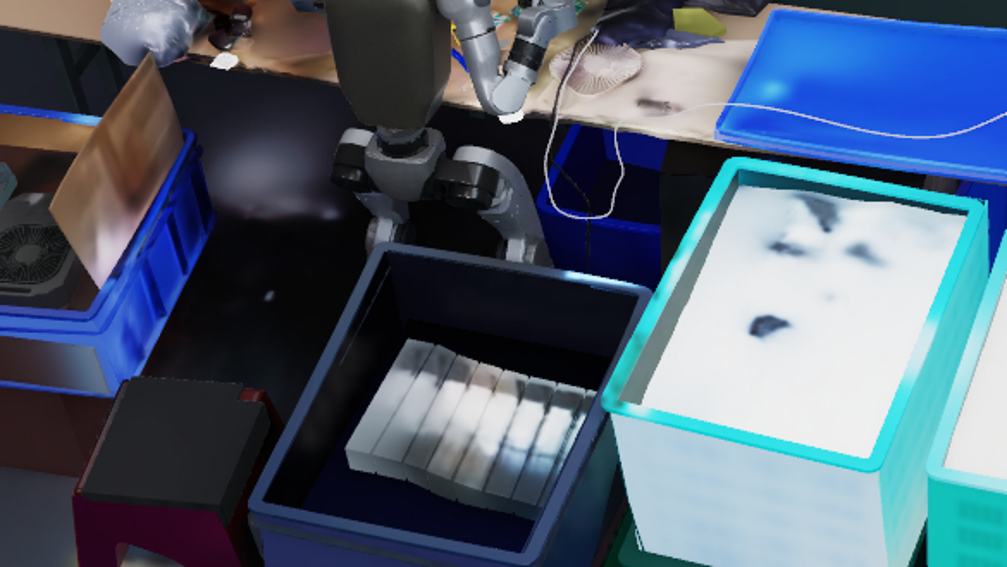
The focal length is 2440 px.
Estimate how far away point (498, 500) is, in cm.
395.6
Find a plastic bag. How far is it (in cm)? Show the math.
Position in the image: (145, 30)
Opposite edges: (108, 9), (190, 44)
Span in the image = sqrt((190 - 108)^2 + (44 - 9)^2) = 89 px
Real span ≈ 18.0 cm
Depth = focal length * real span / span in the image = 2440 * 18.0 / 89 = 493.5 cm
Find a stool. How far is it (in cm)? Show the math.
Position in the image: (160, 457)
Opposite edges: (74, 519), (251, 529)
Span in the image = sqrt((251 - 74)^2 + (529 - 519)^2) = 177 px
Real span ≈ 32.1 cm
Depth = focal length * real span / span in the image = 2440 * 32.1 / 177 = 442.5 cm
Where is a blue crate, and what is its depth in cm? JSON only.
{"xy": [133, 336], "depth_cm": 465.3}
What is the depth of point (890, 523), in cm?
381.2
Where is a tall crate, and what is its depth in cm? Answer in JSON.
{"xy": [818, 529], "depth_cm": 385.0}
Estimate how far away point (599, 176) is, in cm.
538.7
